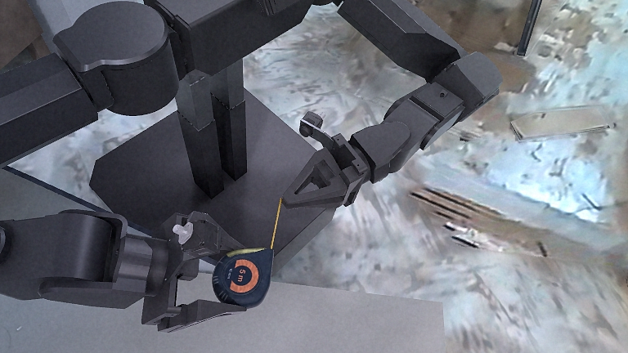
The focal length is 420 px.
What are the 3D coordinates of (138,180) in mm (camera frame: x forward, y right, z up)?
(1266, -535, -11)

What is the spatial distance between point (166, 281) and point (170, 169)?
37.92 inches

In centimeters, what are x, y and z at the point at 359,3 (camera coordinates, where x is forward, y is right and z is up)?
(74.0, 8.1, 30.8)

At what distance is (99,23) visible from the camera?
537 mm

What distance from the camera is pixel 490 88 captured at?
72.2 cm

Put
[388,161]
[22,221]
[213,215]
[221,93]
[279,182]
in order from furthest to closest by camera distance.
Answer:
[279,182]
[213,215]
[221,93]
[388,161]
[22,221]

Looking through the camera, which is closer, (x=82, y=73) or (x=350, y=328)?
(x=82, y=73)

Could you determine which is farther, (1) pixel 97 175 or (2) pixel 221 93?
(1) pixel 97 175

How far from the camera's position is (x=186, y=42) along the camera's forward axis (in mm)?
581

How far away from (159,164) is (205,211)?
0.729 ft

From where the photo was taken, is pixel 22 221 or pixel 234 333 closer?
pixel 22 221

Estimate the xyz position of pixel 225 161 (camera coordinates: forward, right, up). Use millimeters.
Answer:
(1256, -268, 46)

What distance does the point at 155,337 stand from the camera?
0.609m

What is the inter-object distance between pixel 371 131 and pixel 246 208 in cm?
76.7

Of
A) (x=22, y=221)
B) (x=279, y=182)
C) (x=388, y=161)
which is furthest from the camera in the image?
(x=279, y=182)

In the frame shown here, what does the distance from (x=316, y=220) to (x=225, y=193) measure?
297 millimetres

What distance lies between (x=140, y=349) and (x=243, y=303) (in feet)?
0.814

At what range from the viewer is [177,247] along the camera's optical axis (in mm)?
395

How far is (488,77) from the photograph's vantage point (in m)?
0.749

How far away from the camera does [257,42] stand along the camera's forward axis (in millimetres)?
689

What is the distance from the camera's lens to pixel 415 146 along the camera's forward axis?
59.6cm

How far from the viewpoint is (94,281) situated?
35.9 centimetres

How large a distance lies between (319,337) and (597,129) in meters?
1.915
